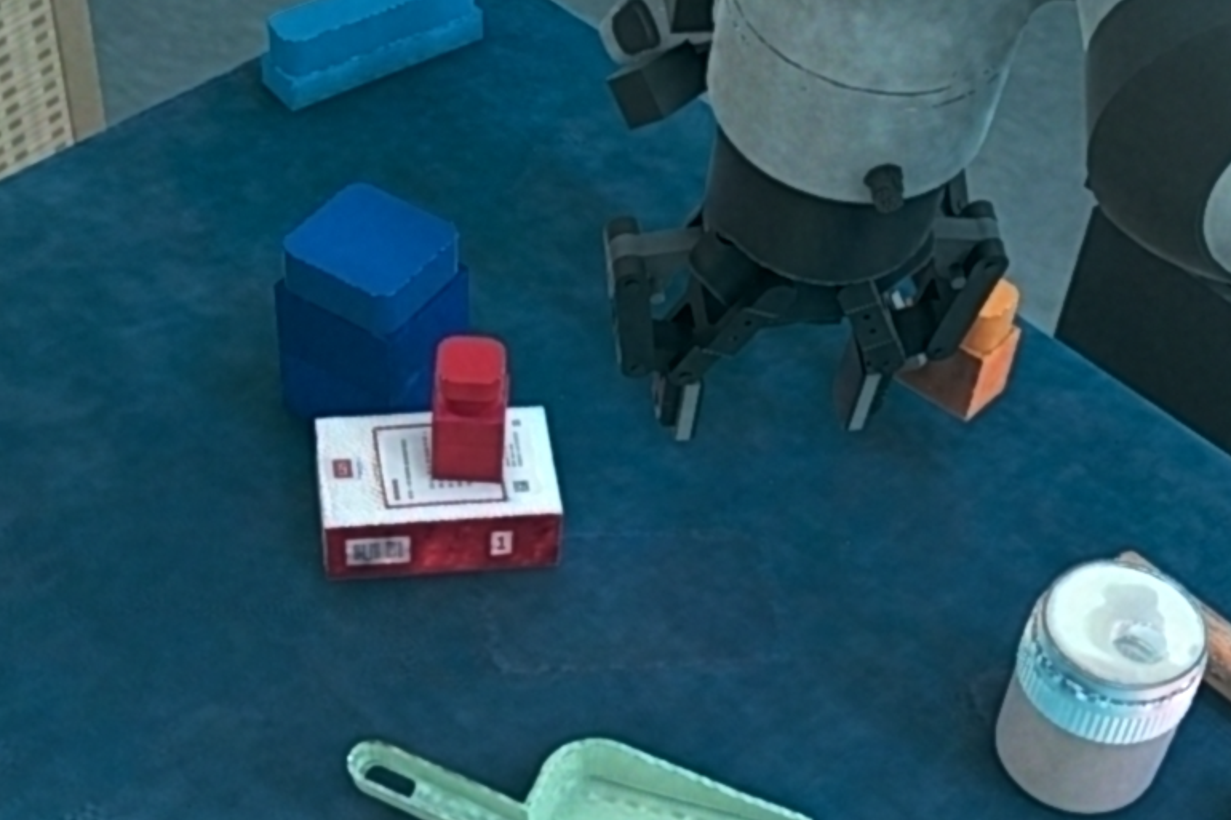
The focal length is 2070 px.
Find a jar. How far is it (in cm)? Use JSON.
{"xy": [1052, 758], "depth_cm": 85.0}
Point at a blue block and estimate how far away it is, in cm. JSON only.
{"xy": [389, 27], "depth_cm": 114.0}
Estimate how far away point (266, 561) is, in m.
0.931
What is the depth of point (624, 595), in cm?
93.3
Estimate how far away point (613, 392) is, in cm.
101.5
